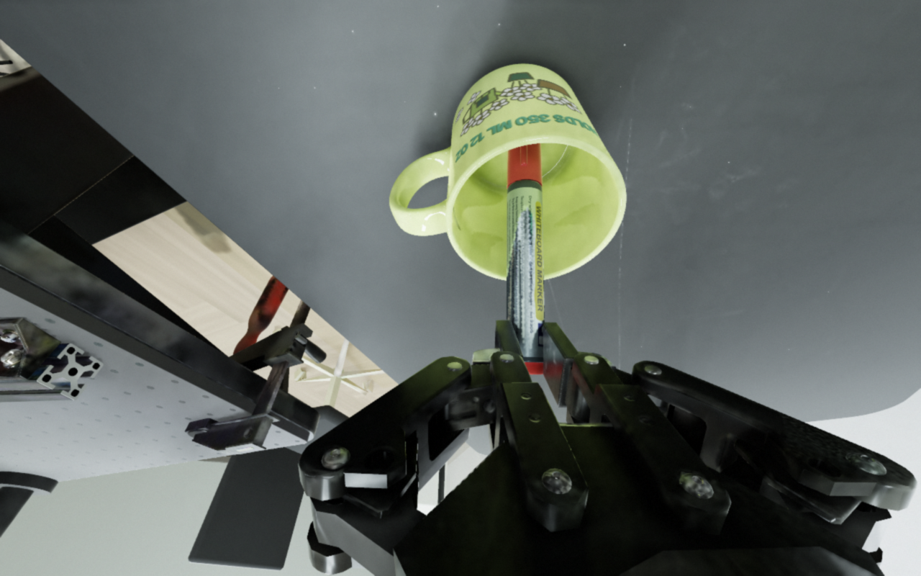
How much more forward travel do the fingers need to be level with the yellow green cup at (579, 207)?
0.060 m
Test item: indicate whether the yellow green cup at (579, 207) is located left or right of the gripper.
right
